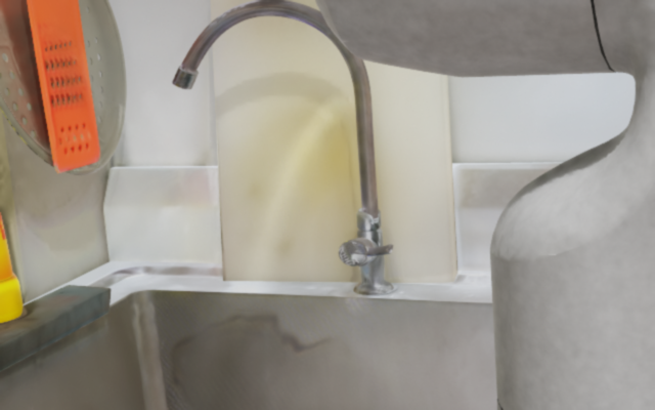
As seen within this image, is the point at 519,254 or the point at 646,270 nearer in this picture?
the point at 646,270

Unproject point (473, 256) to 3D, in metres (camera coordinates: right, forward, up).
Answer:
(0.152, 1.185, -0.054)

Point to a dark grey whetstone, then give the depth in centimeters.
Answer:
(48, 321), 106.9 centimeters

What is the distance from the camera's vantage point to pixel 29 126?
1.130m

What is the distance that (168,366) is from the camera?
1.251 m

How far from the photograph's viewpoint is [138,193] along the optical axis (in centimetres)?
132.7

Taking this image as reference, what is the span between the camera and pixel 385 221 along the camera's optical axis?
46.84 inches

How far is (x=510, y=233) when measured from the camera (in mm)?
455

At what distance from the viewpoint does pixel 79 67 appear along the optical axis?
119.0 cm

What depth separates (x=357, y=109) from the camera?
1.130m

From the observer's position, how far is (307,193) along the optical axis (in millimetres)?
1214

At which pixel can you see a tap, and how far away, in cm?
(377, 271), 116.0 cm

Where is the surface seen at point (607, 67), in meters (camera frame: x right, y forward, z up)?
(0.108, 0.440, 0.053)

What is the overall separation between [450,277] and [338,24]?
2.410ft

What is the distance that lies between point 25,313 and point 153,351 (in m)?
0.199

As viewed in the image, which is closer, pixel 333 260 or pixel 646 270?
pixel 646 270

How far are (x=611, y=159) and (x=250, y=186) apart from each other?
0.827 m

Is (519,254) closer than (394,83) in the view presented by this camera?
Yes

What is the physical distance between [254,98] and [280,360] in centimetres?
28.0

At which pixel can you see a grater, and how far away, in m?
(66, 13), 1.171 m
